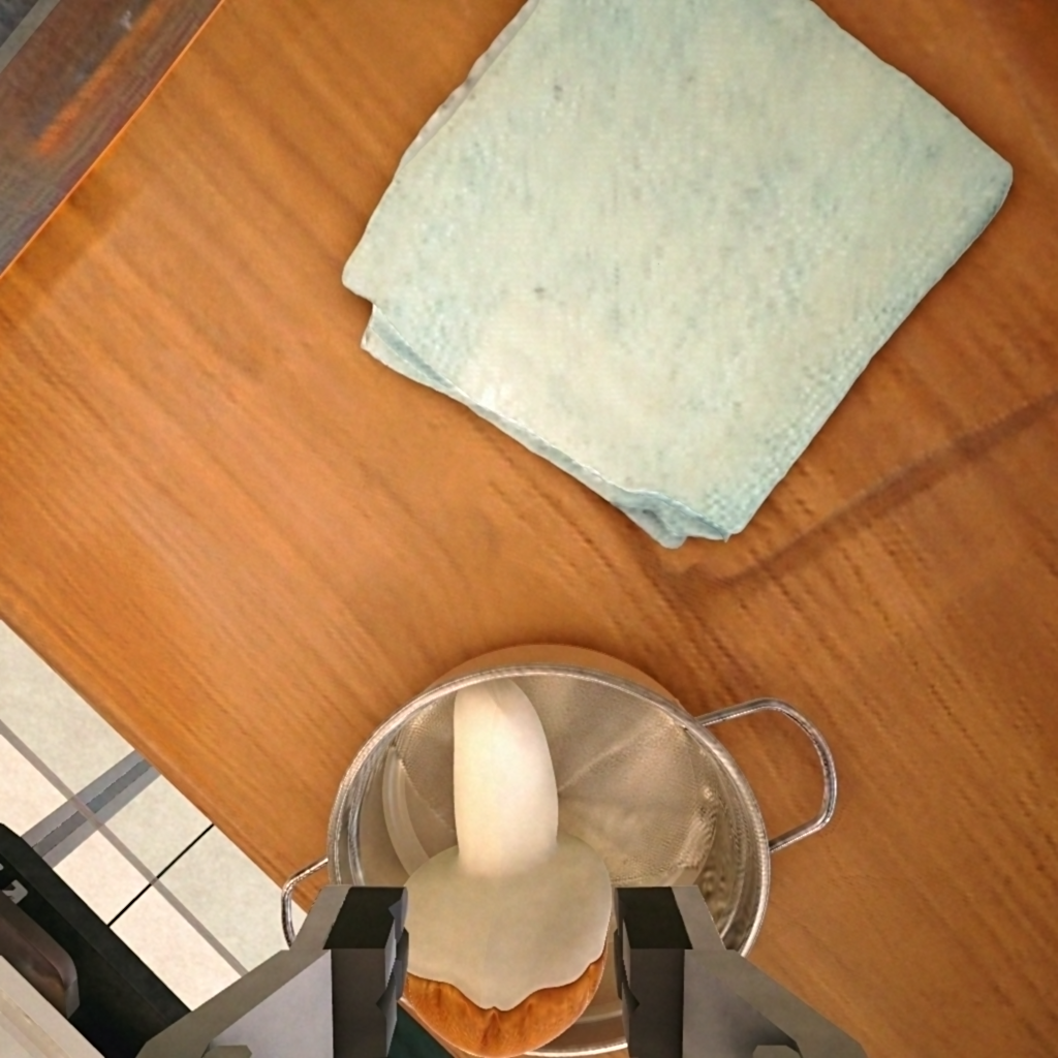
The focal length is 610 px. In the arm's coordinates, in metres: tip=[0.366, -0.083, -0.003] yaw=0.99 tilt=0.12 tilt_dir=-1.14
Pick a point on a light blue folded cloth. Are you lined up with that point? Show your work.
Light blue folded cloth: at (581, 195)
Spot straight below the gripper: (523, 810)
Error right in the image ≈ 0.013 m
Error up in the image ≈ 0.137 m
Image right, in the arm's axes = (cos(yaw), sin(yaw)) = (cos(0.99), sin(0.99)) = (0.549, 0.836)
Image up, in the arm's axes = (-sin(yaw), cos(yaw)) = (-0.836, 0.549)
Move = error right · image right + error up · image up = 0.013 · (0.549, 0.836) + 0.137 · (-0.836, 0.549) = (-0.107, 0.086) m
Target = tip + move = (0.366, -0.083) + (-0.107, 0.086) = (0.259, 0.003) m
Distance to move = √((-0.107)² + 0.086²) = 0.137 m
Lined up (within 0.02 m)? 0.137 ≥ 0.02, so no
